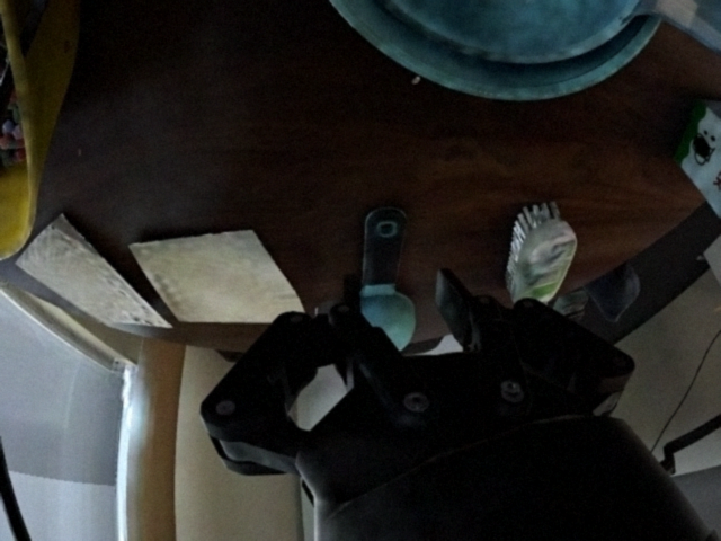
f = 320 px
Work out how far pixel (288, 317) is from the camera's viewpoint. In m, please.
~0.12 m

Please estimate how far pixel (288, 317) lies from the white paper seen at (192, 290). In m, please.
~0.15 m

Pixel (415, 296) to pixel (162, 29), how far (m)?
~0.24 m

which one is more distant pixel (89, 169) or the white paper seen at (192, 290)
the white paper seen at (192, 290)

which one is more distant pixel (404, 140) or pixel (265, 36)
pixel (404, 140)

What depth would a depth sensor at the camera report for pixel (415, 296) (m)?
~0.26 m

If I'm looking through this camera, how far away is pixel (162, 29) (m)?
~0.08 m

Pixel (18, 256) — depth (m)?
~0.16 m

